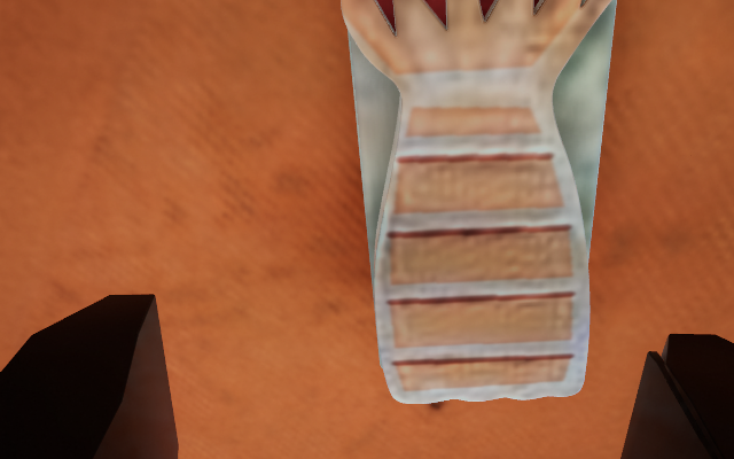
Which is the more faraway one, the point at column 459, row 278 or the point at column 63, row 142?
point at column 63, row 142
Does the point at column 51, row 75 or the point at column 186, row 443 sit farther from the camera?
point at column 186, row 443
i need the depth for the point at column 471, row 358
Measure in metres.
0.120
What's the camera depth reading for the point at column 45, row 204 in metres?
0.139
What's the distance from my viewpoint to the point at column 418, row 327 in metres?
0.116
